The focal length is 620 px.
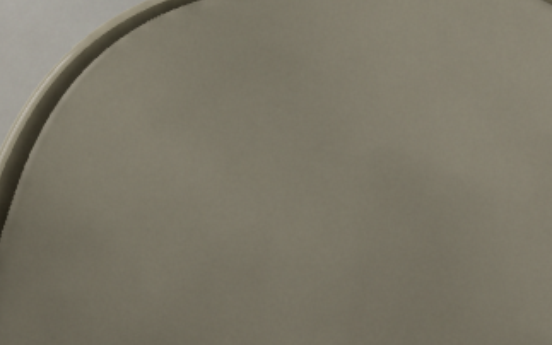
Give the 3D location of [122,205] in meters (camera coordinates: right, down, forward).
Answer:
(-0.027, 0.006, 0.112)

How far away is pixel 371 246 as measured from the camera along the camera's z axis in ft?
0.324

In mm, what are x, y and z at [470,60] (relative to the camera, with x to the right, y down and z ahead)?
(36, -21, 113)

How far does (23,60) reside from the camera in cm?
33.5

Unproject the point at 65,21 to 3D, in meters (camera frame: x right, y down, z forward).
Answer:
(-0.114, -0.083, 0.346)

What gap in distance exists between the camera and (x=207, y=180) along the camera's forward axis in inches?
4.38

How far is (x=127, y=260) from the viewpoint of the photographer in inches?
4.19

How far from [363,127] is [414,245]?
0.024m

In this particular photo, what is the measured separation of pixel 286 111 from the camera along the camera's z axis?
0.115 meters

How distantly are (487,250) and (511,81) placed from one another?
3.3 cm

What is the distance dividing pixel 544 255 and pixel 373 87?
0.042 m

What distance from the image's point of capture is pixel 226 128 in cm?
11.6

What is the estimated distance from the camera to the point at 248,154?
0.112 meters

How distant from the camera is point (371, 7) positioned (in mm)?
124

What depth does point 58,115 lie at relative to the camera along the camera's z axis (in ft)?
0.413
